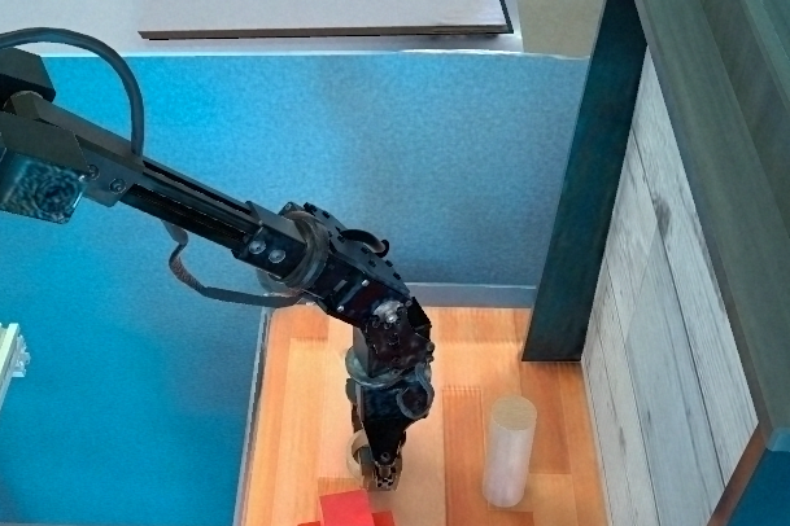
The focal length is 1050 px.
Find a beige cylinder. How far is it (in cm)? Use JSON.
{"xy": [514, 420], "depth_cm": 67.1}
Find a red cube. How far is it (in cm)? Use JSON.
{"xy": [345, 516], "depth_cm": 62.9}
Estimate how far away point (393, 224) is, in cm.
89.8
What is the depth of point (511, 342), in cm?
83.4
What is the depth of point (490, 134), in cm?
83.7
